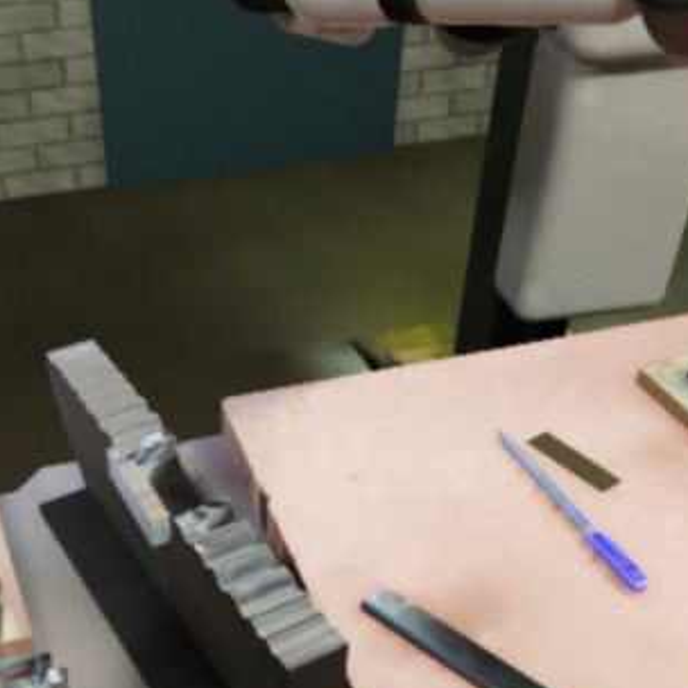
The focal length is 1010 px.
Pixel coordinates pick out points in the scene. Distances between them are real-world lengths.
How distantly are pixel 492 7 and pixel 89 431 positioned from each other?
33.3cm

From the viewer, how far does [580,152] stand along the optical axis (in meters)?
1.018

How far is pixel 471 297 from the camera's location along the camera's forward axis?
1325 mm

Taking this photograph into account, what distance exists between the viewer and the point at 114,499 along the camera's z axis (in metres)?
0.596

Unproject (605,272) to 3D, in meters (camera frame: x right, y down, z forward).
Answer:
(0.266, -0.069, 1.106)

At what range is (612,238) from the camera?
1.085 meters

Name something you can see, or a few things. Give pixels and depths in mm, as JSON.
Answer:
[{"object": "grey toothed rack", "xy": [200, 560], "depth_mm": 492}]

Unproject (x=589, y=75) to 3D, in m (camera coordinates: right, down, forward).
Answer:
(0.215, -0.235, 0.977)

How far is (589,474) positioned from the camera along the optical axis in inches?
25.72

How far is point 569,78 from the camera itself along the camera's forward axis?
38.68 inches

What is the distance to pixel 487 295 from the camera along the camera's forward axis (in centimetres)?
127.6

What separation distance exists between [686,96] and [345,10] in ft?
1.598

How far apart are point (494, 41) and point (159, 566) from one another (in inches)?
24.23

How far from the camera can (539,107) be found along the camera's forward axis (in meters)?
1.032
